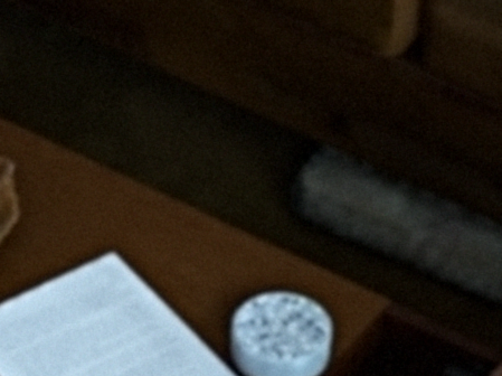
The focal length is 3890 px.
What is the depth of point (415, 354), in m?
4.37
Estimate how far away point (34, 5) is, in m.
5.19
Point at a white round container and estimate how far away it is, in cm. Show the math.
Position in the image: (281, 323)
Opposite edges: (232, 339), (330, 339)
Span in the image = 330 - 232 = 98 px
Physical span ≈ 10.7 cm
Depth = focal length × physical span / span in the image = 3890 × 10.7 / 98 = 424.7 cm
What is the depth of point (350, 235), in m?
5.07
